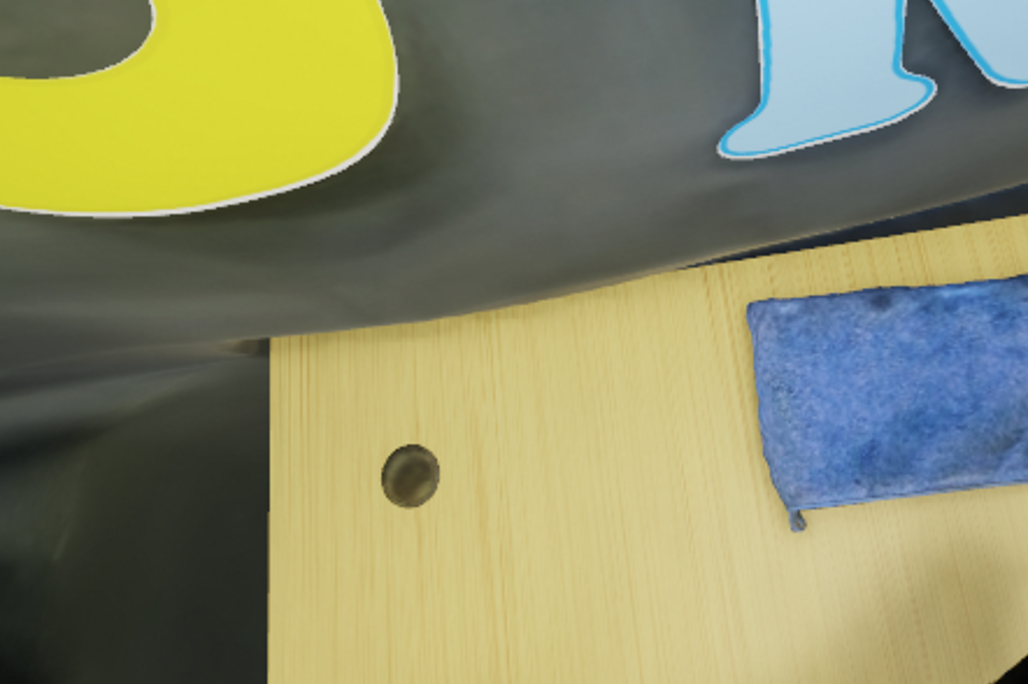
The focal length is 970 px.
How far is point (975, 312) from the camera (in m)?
0.818
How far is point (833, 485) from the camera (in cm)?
79.8
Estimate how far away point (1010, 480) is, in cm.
79.3
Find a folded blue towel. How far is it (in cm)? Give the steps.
Position in the image: (845, 359)
Endpoints: (983, 279), (1007, 486)
Size in the image = √((1007 − 983)² + (486 − 279)²) = 208 px
Real size ≈ 17.1 cm
Depth = focal length × real size ÷ size in the image = 970 × 17.1 ÷ 208 = 79.7 cm
